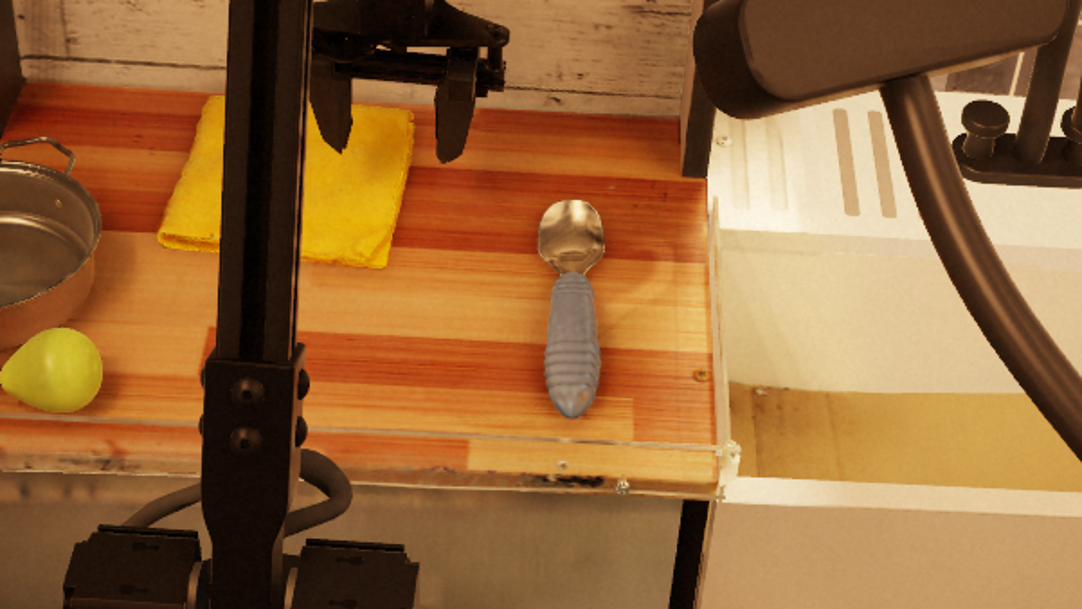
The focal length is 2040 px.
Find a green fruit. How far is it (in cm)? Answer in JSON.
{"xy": [51, 375], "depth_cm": 81.4}
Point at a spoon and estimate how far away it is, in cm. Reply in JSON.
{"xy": [560, 249], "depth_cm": 93.9}
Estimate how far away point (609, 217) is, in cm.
96.2
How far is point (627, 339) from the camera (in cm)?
90.2
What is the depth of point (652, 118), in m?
1.021
